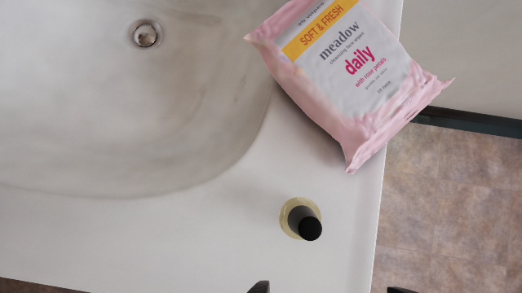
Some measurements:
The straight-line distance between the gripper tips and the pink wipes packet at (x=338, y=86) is 0.144 m.
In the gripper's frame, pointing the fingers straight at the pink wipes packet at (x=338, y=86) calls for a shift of 0.025 m to the right and 0.130 m up.
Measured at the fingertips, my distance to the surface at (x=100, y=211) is 0.205 m.
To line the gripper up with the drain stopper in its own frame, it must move 0.272 m up.
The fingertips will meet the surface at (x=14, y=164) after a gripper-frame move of 0.299 m to the left, 0.073 m up and 0.134 m forward.
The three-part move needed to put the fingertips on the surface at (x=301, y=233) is 0.010 m to the left, 0.025 m up and 0.026 m forward.
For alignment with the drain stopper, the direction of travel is left.
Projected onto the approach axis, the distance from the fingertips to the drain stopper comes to 0.223 m.
